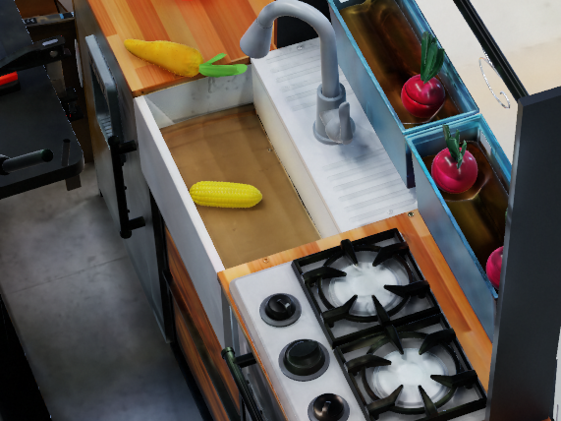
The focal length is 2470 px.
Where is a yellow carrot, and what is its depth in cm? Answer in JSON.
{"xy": [167, 60], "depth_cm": 316.4}
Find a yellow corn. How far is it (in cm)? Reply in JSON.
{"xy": [211, 195], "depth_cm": 313.5}
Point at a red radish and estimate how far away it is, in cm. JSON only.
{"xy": [422, 102], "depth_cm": 294.1}
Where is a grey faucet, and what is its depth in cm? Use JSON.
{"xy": [253, 37], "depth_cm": 301.0}
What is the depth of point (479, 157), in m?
2.904
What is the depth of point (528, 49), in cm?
401.5
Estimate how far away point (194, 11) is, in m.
3.260
